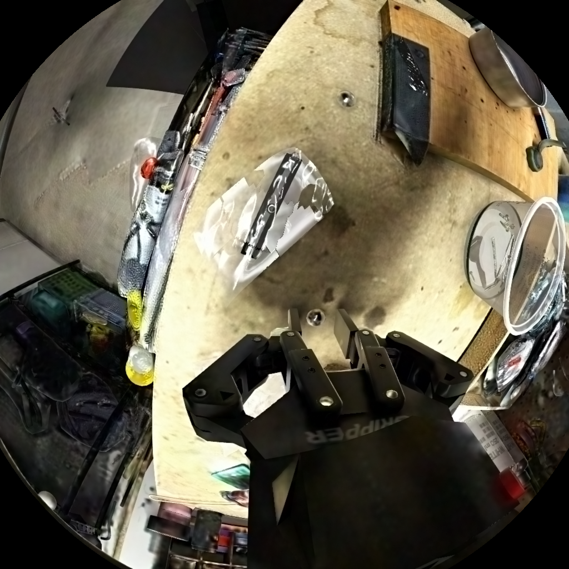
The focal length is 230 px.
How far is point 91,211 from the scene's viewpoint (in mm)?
950

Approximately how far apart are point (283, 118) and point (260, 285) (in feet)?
0.390

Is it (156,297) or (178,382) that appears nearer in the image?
(178,382)

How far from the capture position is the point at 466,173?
0.429 feet

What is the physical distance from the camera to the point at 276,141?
127mm

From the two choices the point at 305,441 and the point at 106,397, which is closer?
the point at 305,441

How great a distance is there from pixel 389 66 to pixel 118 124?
1.406m

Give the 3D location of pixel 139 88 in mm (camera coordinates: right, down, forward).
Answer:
(-780, -1059, 704)

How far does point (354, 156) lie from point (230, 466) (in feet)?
1.397

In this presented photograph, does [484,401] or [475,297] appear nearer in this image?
[475,297]

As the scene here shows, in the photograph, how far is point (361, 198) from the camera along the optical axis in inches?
5.57

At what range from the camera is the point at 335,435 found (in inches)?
2.43

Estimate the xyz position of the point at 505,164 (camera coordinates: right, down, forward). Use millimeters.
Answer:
(190, -103, 106)

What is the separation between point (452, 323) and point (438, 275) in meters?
0.063

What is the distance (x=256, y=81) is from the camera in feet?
0.358

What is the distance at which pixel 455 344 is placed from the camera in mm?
194

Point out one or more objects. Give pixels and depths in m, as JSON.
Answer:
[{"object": "clear plastic container", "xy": [499, 274], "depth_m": 0.109}, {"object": "wooden board", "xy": [434, 106], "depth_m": 0.097}]

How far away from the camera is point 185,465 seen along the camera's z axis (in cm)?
28.2
